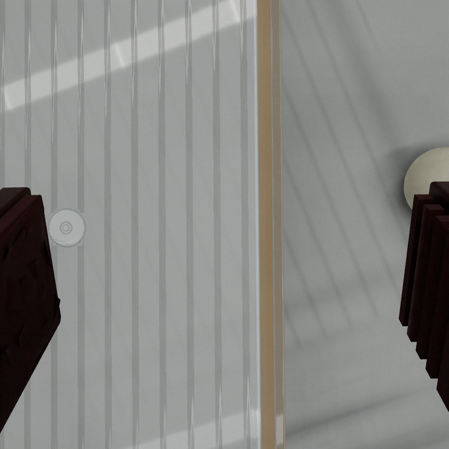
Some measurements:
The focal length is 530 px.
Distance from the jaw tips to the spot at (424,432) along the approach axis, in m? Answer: about 0.077 metres
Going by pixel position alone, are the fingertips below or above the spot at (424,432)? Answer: above
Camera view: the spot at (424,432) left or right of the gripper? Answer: right
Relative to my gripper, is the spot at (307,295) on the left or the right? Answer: right
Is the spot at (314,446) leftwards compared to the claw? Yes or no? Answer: no
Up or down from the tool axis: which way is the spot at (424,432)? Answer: down
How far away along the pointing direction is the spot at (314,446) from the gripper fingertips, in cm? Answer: about 7.7 centimetres
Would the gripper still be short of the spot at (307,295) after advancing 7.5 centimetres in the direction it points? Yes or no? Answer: yes
